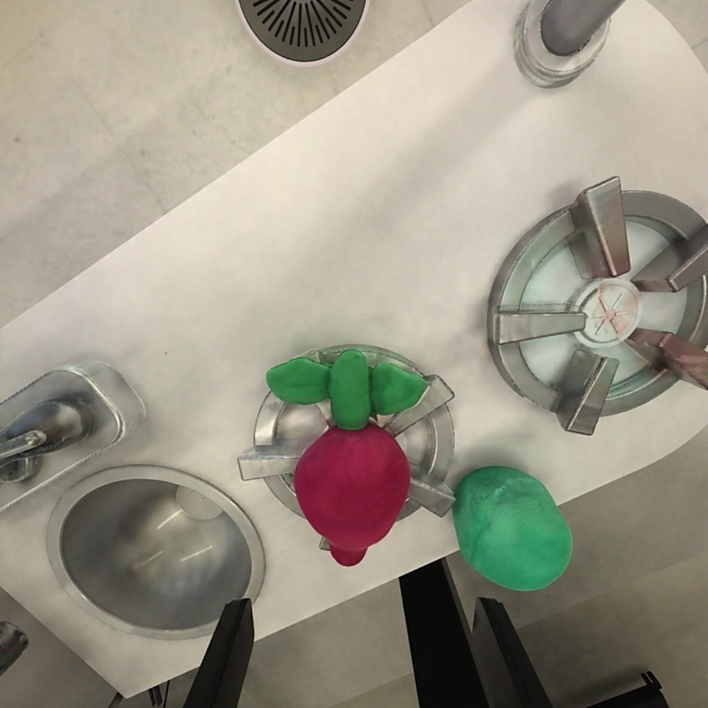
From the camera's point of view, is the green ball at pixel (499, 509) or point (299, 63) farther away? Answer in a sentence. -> Given point (299, 63) and the green ball at pixel (499, 509), the farther one from the lens is point (299, 63).
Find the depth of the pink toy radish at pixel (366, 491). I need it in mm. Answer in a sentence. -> The depth of the pink toy radish at pixel (366, 491) is 128 mm.
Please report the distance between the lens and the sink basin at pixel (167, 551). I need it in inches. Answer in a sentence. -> The estimated depth of the sink basin at pixel (167, 551) from the camera is 10.6 in.
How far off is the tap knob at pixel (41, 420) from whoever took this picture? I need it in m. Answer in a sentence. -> The distance between the lens and the tap knob at pixel (41, 420) is 0.146 m.
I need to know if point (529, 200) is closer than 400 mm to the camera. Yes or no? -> Yes
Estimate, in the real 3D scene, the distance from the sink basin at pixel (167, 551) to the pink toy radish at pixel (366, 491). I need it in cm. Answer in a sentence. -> In the real scene, the sink basin at pixel (167, 551) and the pink toy radish at pixel (366, 491) are separated by 26.5 cm, point to point.
